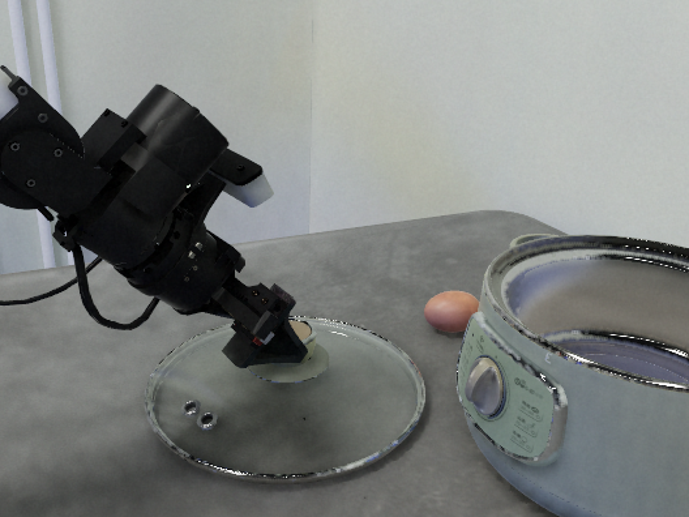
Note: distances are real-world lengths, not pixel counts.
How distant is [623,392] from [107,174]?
335 mm

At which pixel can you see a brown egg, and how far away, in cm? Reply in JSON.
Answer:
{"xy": [454, 306], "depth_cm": 70.8}

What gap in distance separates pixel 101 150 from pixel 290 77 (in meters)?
1.20

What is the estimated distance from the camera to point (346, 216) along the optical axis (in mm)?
1582

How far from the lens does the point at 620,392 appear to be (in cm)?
42.1

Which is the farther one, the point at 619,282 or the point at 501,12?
the point at 501,12

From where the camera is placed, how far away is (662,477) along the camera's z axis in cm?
42.8

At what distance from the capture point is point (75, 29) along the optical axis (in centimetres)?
134.4

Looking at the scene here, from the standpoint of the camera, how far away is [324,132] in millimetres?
1607

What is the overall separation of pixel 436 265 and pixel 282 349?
376mm

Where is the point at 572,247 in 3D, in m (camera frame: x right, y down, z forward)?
(0.198, -0.010, 0.615)

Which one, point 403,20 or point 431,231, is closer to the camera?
point 431,231

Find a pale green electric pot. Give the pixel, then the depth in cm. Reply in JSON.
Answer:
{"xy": [563, 351], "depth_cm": 43.9}

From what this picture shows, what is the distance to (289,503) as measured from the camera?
0.51 m

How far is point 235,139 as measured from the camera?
5.195 feet

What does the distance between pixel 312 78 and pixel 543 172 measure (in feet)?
2.46

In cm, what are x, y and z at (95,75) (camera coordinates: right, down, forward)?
(-48.6, -35.9, 139.2)

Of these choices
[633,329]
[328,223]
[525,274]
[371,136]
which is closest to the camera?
[525,274]

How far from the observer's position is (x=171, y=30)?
1.43 metres

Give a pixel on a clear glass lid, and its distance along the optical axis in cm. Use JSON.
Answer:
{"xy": [290, 432], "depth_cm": 53.9}
